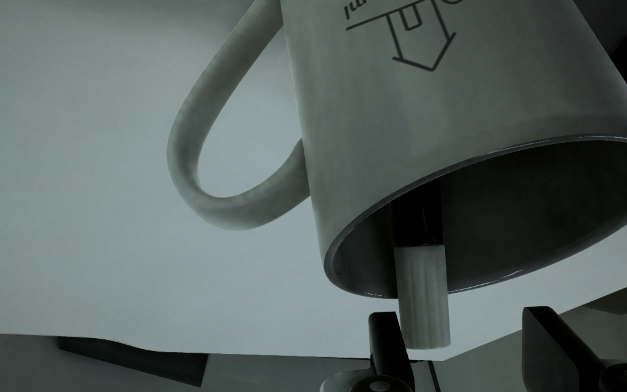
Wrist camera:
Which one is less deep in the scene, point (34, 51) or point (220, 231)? Point (34, 51), I think.
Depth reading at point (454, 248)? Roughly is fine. Point (454, 248) sits about 20 centimeters away.
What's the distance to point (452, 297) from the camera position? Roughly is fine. Approximately 65 centimeters.
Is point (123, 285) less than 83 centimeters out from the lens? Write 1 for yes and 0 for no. 1
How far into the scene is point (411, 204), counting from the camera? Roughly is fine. Approximately 17 centimeters.
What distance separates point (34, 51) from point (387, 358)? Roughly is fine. Around 19 centimeters, point to point.
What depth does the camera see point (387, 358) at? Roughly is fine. About 14 centimeters.
